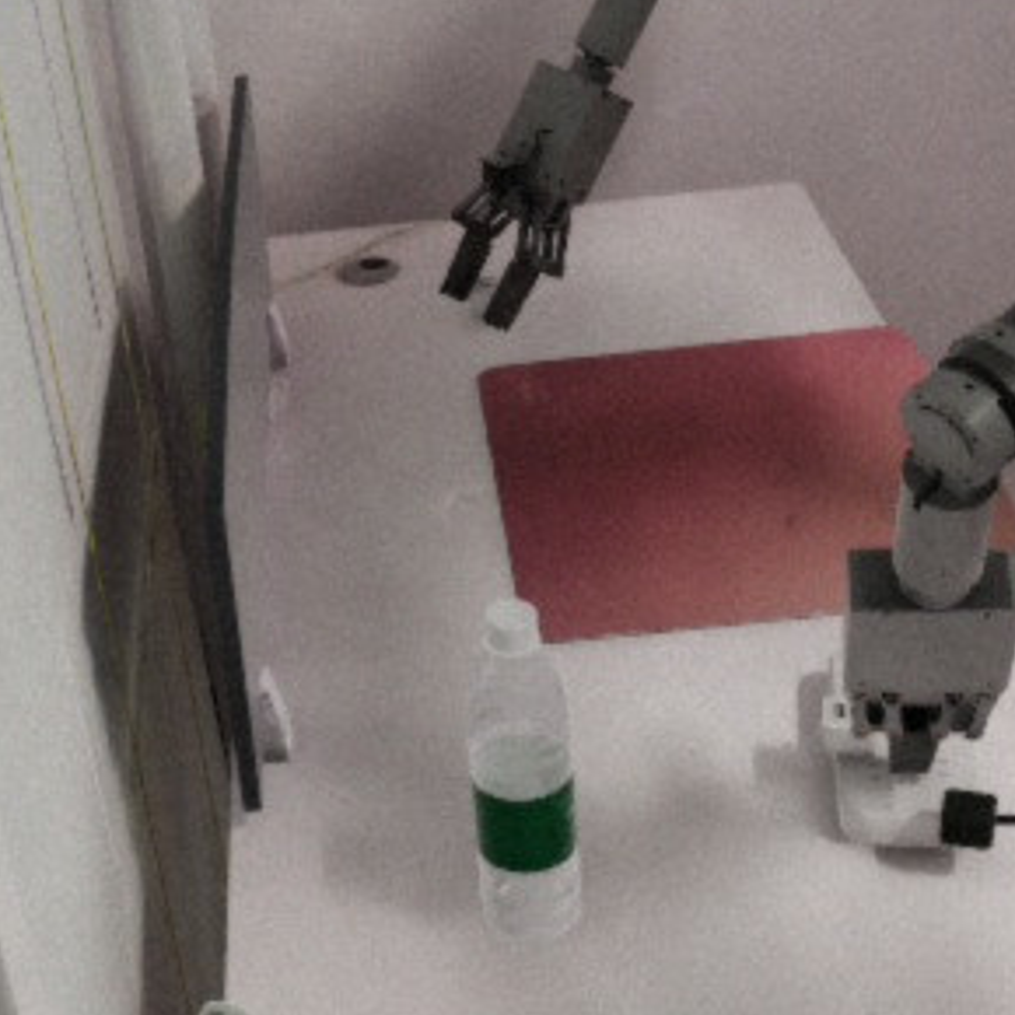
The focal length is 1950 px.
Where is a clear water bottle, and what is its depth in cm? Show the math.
Location: (523, 698)
Opposite edges: (473, 799), (573, 791)
Size in pixels = √((573 - 473)² + (799 - 791)²) = 100 px
Physical size ≈ 5.8 cm
Depth = focal length · physical size / size in pixels = 1950 · 5.8 / 100 = 113.1 cm
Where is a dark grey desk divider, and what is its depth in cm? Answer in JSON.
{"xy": [229, 341], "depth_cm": 135.5}
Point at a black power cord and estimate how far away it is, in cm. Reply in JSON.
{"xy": [978, 831], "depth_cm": 115.7}
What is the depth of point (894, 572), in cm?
105.7
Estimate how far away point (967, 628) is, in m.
1.05
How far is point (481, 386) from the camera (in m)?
1.79
